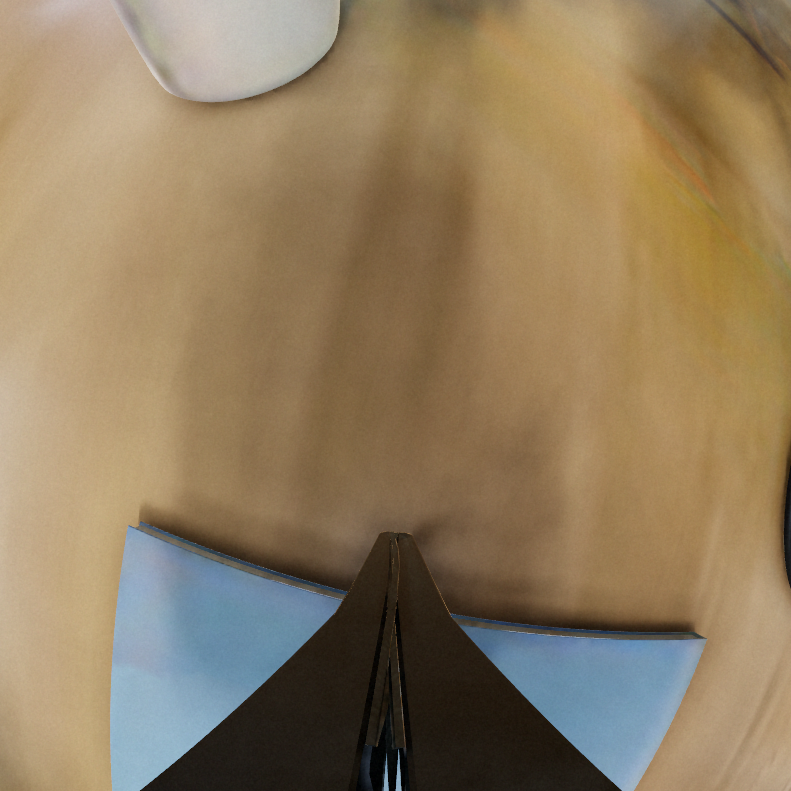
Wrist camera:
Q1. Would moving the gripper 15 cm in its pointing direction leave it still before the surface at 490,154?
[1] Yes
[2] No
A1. 2

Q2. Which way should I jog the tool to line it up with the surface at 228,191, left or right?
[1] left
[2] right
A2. 1

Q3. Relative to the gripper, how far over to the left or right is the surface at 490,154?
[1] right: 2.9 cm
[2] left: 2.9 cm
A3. 1

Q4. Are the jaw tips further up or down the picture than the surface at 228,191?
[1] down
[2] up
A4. 1

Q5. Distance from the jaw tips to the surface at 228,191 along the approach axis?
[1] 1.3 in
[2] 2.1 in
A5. 2

